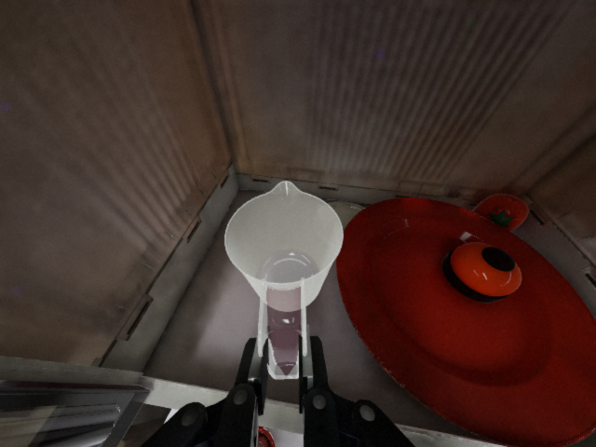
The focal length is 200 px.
<question>what is distance of the toy tomato at (x=503, y=209) to the camera
(Unit: inches)</question>
<answer>10.4</answer>
<question>So how far is the orange dome at (x=496, y=266) from the clear measuring jug at (x=279, y=237) (inches)?</question>
<answer>8.9</answer>
<question>Report the depth value at the orange dome at (x=496, y=266). (Unit: inches)</question>
<answer>7.9</answer>
<question>Compute the depth of the clear measuring jug at (x=279, y=237) in camera coordinates. (Unit: inches)</question>
<answer>8.0</answer>
<question>the camera and point (x=45, y=118) more than 2 in apart?</question>
<answer>Yes</answer>
